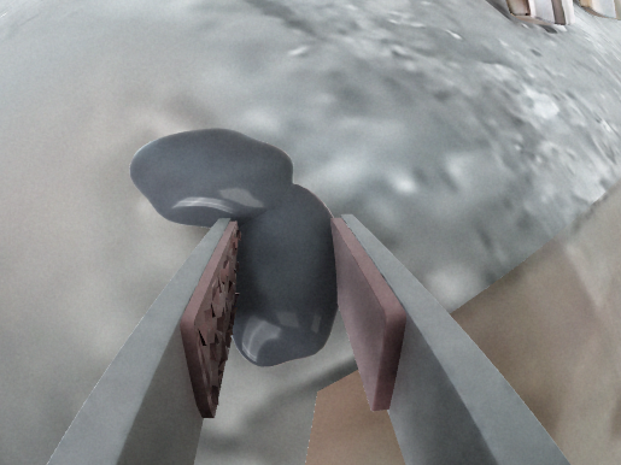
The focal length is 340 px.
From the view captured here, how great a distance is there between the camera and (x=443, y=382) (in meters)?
0.03

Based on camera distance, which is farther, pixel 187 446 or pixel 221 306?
pixel 221 306

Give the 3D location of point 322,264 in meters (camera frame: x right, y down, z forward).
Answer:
(0.003, 0.008, 0.087)

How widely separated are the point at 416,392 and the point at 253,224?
0.216 feet

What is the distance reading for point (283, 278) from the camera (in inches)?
3.25

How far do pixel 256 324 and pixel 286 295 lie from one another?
0.01 meters

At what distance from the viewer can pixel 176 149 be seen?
0.10 m

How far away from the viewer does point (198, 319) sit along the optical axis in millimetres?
45

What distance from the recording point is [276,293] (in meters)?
0.08

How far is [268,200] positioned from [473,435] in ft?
0.26

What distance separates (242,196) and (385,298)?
5.7 cm

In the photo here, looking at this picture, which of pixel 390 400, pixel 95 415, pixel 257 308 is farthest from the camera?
pixel 257 308

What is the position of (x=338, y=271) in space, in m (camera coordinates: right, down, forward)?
(0.007, 0.010, 0.084)

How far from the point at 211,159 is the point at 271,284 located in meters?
0.04

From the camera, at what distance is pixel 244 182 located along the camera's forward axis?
3.70 inches

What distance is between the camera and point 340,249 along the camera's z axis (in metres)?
0.08

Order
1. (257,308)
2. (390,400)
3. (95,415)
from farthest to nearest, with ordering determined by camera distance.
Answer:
(257,308), (390,400), (95,415)

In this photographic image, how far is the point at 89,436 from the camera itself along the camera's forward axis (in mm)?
21

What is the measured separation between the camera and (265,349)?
0.08 meters

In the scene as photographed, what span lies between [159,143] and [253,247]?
2.07 inches

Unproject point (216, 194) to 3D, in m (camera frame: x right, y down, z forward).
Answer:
(-0.026, -0.011, 0.093)

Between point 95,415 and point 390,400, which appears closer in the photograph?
point 95,415

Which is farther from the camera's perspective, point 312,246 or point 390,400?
point 312,246
